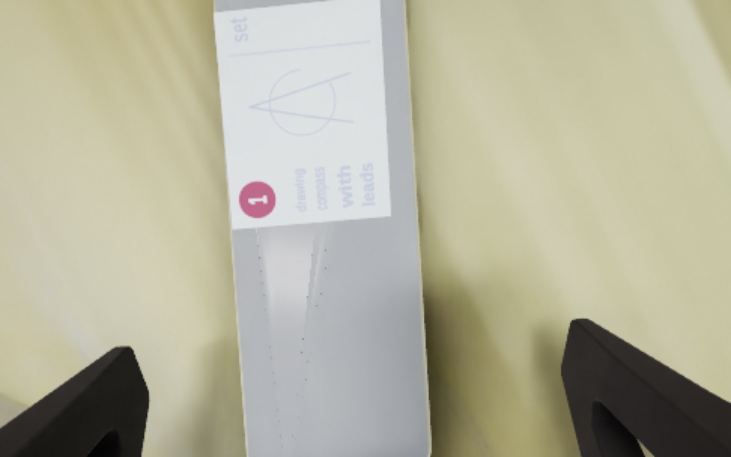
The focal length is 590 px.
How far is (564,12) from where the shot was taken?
0.153m

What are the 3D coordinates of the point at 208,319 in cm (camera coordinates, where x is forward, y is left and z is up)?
(15.0, 4.0, -2.3)

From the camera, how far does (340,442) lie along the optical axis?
5.22 inches

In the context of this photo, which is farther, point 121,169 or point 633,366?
point 121,169

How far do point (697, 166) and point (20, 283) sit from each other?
0.175 meters

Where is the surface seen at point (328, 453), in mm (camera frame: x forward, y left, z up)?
(132, 8, -52)

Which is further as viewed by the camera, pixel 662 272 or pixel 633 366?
pixel 662 272

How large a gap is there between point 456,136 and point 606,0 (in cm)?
5.1

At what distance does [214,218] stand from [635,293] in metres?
0.109

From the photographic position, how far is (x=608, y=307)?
15.2cm

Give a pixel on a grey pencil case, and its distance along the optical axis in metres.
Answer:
(352,271), 0.134 metres

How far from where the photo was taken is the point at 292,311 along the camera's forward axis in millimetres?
133

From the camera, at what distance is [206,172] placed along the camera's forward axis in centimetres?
15.1

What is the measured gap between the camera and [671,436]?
7.4 cm

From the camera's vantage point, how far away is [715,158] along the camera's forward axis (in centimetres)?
15.3

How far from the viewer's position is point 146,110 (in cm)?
15.1

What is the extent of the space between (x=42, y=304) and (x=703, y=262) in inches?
6.66
